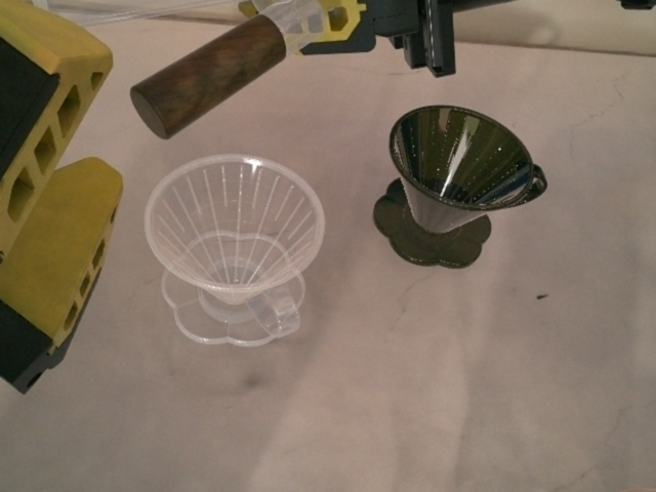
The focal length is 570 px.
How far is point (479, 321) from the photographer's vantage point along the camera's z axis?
0.425 m

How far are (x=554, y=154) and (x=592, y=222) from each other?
0.088 m

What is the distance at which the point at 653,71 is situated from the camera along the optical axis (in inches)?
27.09

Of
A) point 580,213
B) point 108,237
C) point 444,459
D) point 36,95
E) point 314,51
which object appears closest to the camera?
point 36,95

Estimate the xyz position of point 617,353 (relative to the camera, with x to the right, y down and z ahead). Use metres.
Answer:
(0.216, 0.080, 0.426)

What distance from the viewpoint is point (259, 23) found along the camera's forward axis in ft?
0.734

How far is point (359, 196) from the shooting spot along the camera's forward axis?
48.7 cm

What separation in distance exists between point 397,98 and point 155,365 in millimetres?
359

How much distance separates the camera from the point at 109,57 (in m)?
0.142

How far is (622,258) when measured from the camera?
0.487 m

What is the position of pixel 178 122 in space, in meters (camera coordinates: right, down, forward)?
(-0.055, -0.045, 0.209)

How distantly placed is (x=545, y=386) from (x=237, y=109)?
0.354 metres

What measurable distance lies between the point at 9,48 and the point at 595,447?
1.298 feet

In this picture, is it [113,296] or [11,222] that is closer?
[11,222]

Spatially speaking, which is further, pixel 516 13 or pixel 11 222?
pixel 516 13

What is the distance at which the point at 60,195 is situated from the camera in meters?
0.193

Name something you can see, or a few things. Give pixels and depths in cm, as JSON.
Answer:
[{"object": "clear carafe", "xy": [191, 89], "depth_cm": 20.8}, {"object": "dark green coffee dripper", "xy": [446, 161], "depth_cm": 45.6}, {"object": "clear dripper", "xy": [207, 197], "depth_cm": 37.5}]

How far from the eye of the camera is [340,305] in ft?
1.363
